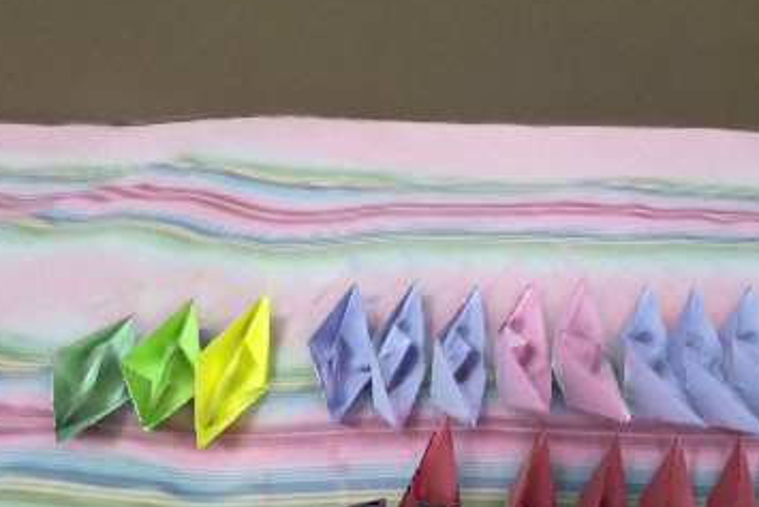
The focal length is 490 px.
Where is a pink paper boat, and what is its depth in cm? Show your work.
Location: (582, 351)
Edge pixels: (551, 365), (604, 348)
Size in the image = √((604 − 551)² + (365 − 348)²) = 56 px
Real size ≈ 2.7 cm
Distance from the camera = focal length × real size ÷ size in the image = 490 × 2.7 ÷ 56 = 23.6 cm
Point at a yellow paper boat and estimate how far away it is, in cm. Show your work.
Location: (244, 366)
Edge pixels: (209, 343), (258, 396)
Size in the image = √((258 − 209)² + (396 − 343)²) = 72 px
Real size ≈ 3.6 cm
Distance from the camera = focal length × real size ÷ size in the image = 490 × 3.6 ÷ 72 = 24.5 cm
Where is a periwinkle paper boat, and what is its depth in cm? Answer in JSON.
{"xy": [642, 330], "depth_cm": 26.1}
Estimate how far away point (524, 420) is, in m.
0.237
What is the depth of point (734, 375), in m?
0.238
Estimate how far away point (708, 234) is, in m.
0.322
